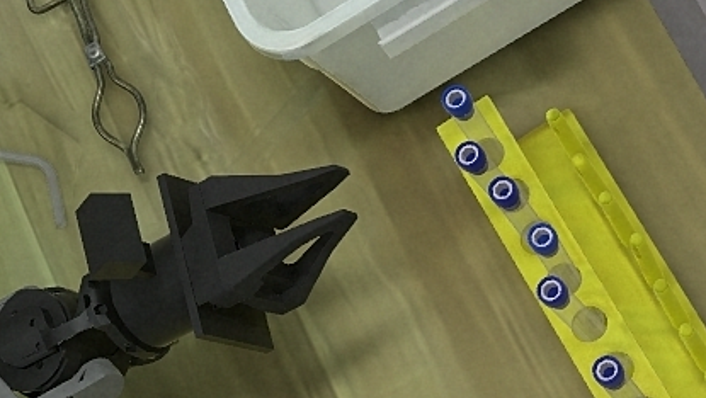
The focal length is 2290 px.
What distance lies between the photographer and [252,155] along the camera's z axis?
1.525 m

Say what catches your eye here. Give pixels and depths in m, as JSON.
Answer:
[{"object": "bent tube", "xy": [41, 165], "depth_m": 1.572}]

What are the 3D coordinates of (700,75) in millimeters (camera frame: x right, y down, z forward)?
(341, -122, 2242)

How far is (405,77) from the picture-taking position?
1.453 meters

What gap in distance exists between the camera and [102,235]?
125.2cm

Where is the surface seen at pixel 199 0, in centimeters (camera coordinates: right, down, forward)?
(-10.4, -13.5, 158.1)

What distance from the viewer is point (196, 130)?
1.547m

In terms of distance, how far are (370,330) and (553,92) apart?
7.56 inches

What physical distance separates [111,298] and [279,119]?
0.232 m

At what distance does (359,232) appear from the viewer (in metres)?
1.478

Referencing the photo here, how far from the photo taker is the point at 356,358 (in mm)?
1449

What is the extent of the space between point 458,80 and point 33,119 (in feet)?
1.007

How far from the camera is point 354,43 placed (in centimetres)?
137.9

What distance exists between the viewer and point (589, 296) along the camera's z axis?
1.310 m
